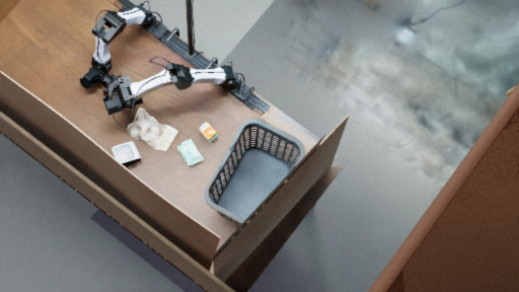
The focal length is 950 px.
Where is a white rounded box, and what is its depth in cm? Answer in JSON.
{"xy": [123, 154], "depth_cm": 426.6}
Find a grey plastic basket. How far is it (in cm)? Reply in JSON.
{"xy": [251, 186], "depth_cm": 425.6}
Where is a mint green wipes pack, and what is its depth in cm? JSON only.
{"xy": [190, 151], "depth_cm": 429.8}
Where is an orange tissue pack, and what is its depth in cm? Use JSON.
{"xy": [208, 131], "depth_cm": 430.3}
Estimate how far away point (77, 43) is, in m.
4.47
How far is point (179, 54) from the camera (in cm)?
445.3
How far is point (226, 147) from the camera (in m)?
4.34
